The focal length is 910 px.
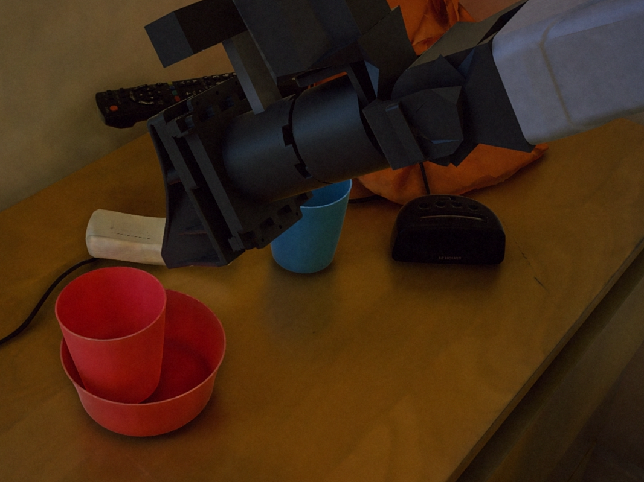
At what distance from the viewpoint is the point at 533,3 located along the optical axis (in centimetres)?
43.7

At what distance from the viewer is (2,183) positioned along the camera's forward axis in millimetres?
866

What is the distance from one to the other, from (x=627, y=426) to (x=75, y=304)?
97.9 centimetres

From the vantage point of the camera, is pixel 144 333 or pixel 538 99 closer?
pixel 538 99

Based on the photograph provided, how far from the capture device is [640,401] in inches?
52.33

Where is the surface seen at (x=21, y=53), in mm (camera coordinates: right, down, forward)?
(-272, -170, 818)

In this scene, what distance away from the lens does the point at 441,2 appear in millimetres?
1020

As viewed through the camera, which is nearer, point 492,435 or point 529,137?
point 529,137

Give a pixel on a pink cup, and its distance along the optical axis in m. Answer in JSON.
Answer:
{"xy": [119, 310], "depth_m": 0.688}

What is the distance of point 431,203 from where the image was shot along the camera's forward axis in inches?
32.67

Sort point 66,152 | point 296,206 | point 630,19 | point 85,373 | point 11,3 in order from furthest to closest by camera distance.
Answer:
point 66,152 > point 11,3 > point 85,373 > point 296,206 > point 630,19

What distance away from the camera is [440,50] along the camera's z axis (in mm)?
445

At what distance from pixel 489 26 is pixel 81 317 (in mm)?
380

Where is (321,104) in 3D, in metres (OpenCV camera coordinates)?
(0.000, -0.074, 0.491)

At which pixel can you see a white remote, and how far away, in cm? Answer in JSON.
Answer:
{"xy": [130, 249], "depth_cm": 78.5}

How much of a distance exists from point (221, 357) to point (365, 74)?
276 mm

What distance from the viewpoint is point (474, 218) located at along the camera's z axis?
815 mm

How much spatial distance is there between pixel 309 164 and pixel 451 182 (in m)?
0.422

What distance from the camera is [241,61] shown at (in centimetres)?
52.0
